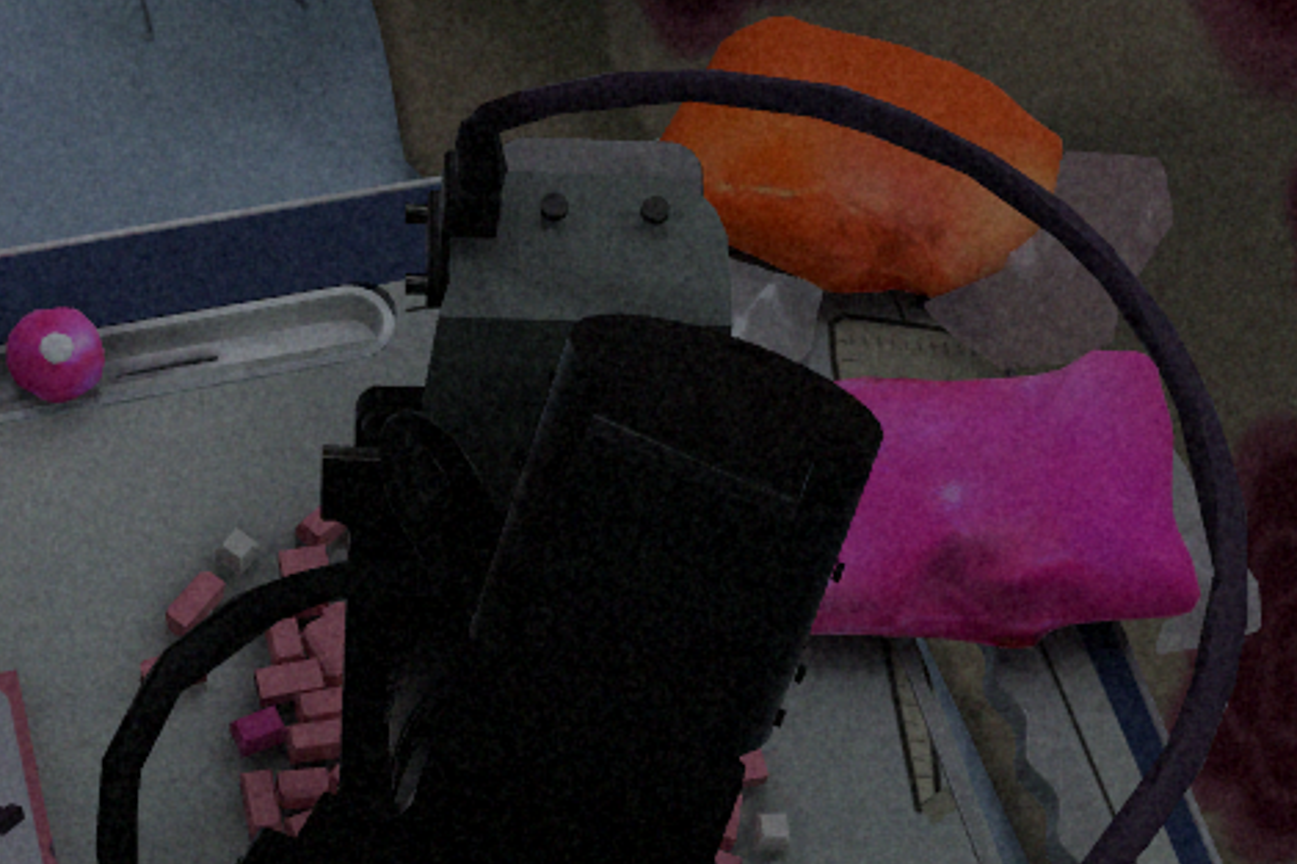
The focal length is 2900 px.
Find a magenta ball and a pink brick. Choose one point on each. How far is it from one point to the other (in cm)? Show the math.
Magenta ball: pixel (37, 354), depth ≈ 77.2 cm
Pink brick: pixel (271, 683), depth ≈ 74.0 cm
Offset in the image plane ≈ 10.7 cm
Depth offset = 77.2 − 74.0 = 3.2 cm
Straight-line distance = √(offset in the image plane² + depth offset²) = √(10.7² + 3.2²) = 11.2 cm
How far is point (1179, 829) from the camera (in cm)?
75.6
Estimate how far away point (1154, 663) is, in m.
1.051
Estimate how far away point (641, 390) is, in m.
0.478
